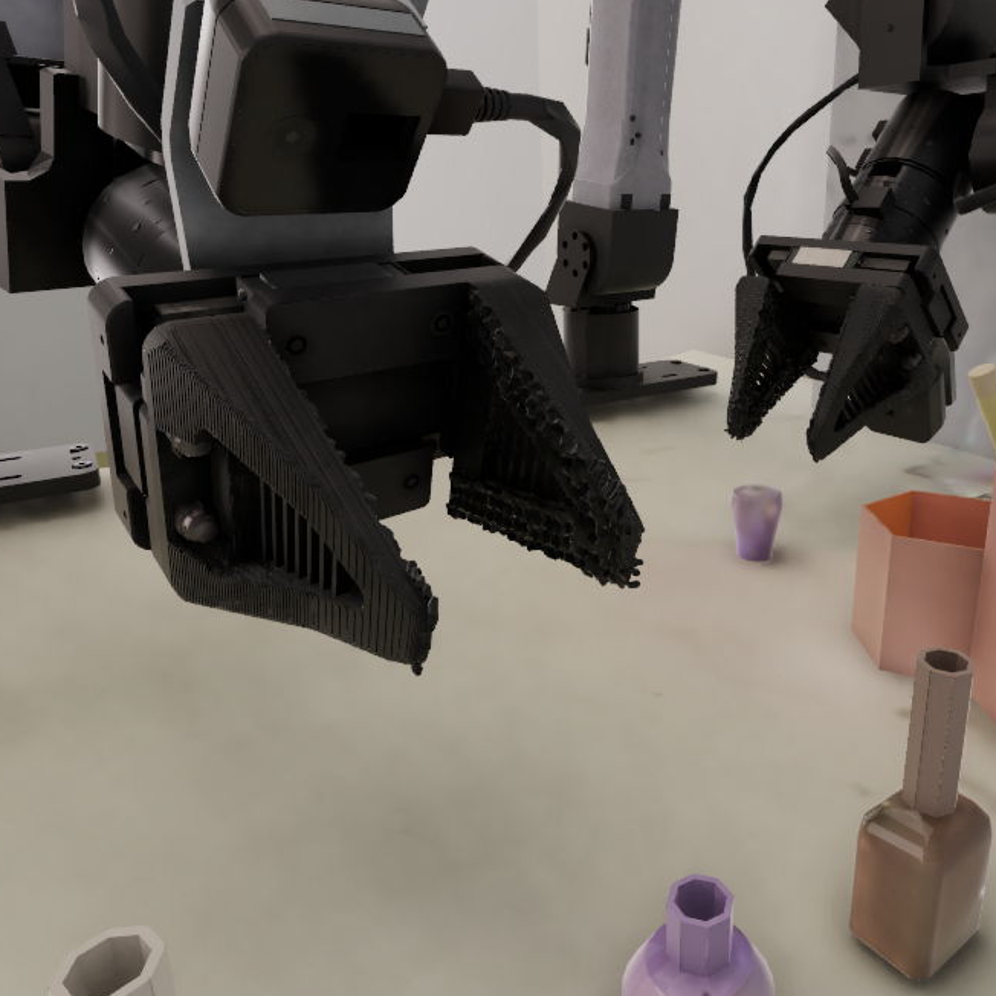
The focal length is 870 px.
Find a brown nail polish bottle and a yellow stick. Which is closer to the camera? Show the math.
Brown nail polish bottle: pixel (906, 885), depth ≈ 19.6 cm
Yellow stick: pixel (995, 416), depth ≈ 27.8 cm
Depths: 19.6 < 27.8
Closer to the camera: brown nail polish bottle
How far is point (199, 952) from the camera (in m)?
0.212
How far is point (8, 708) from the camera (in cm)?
31.0
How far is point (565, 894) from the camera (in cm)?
22.8
